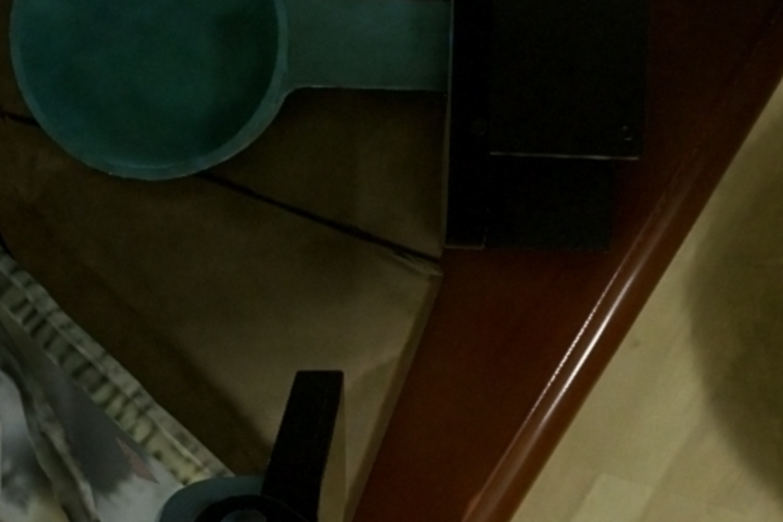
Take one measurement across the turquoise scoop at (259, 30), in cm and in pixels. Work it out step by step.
True size ≈ 16.1 cm
Edge pixels: (10, 20), (647, 46)
Size in pixels = √((647 - 10)² + (46 - 20)²) = 638 px
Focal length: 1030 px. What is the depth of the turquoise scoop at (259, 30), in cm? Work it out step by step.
Distance from the camera = focal length · true size / size in pixels = 1030 · 16.1 / 638 = 26.0 cm
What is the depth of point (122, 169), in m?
0.26
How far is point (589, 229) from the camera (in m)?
0.27
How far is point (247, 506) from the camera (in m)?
0.11
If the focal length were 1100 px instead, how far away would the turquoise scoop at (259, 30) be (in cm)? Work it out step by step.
Distance from the camera = focal length · true size / size in pixels = 1100 · 16.1 / 638 = 27.8 cm
